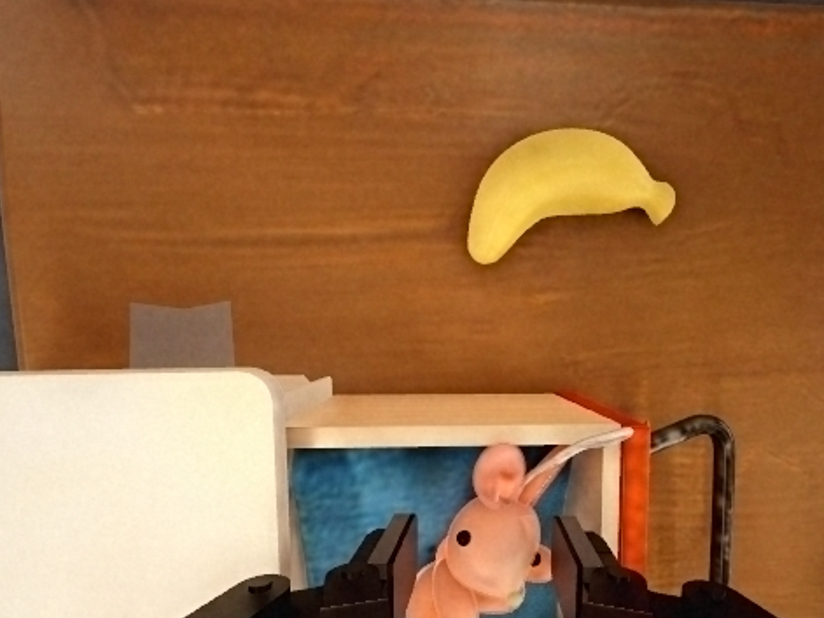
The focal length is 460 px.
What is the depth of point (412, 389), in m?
0.225
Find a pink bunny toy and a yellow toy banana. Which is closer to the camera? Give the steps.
Pink bunny toy: at (485, 576), depth ~ 14.2 cm
Yellow toy banana: at (501, 205), depth ~ 19.7 cm
Comparison: 14.2 < 19.7
Closer: pink bunny toy
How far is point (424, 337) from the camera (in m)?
0.223
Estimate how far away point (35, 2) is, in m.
0.198
